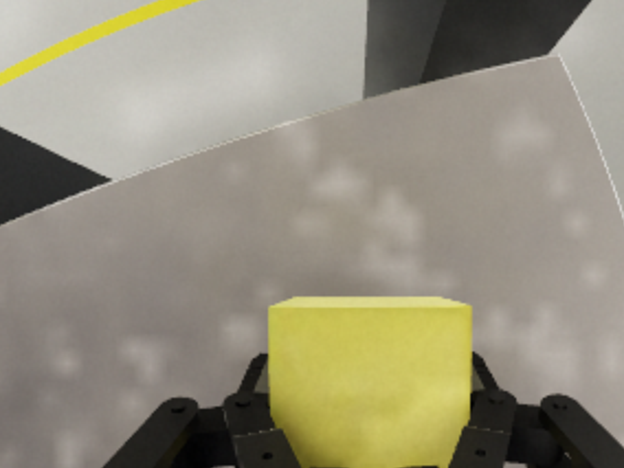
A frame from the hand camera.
If I'm looking through this camera, how far away is the point at [255, 418]? (Unit: cm) Answer: 11.7
How far is the point at [387, 354] from where the picture was taken? (Unit: cm) Answer: 12.3
Depth estimate for the point at [91, 341], please. (Unit: cm) Answer: 21.7
The point at [25, 361] is how far from the camera? (Unit: cm) Answer: 22.0
How far is the point at [82, 442] from me, looking through this camera? (Unit: cm) Answer: 21.2
